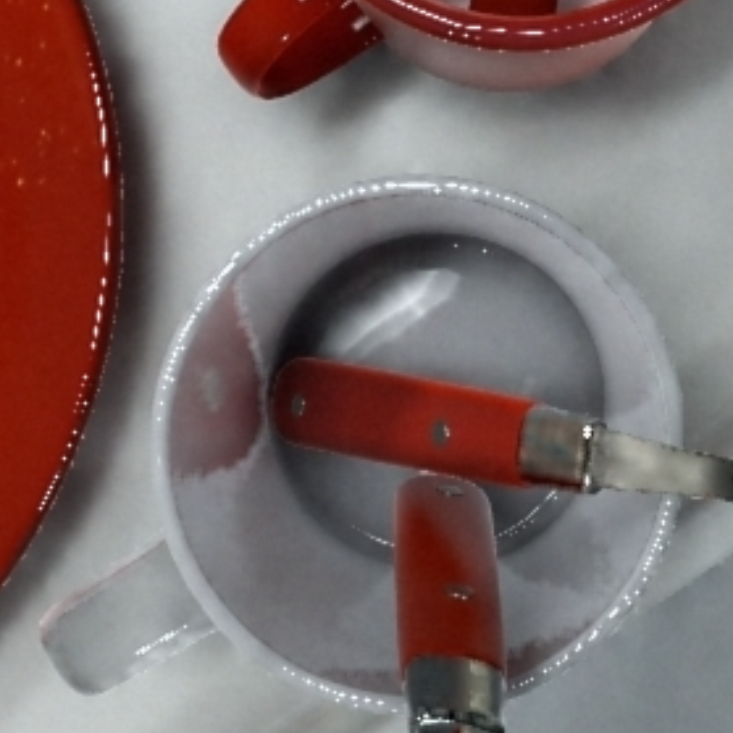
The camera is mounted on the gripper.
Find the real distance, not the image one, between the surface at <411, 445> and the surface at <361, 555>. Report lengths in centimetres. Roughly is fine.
approximately 5 centimetres
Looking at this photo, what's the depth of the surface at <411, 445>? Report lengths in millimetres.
approximately 237 millimetres
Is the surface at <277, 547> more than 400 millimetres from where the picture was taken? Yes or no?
no
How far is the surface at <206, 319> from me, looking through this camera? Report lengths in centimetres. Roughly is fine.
approximately 20 centimetres
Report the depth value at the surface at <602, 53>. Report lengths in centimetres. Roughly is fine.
approximately 26 centimetres
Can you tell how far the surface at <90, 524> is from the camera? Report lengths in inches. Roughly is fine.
approximately 12 inches
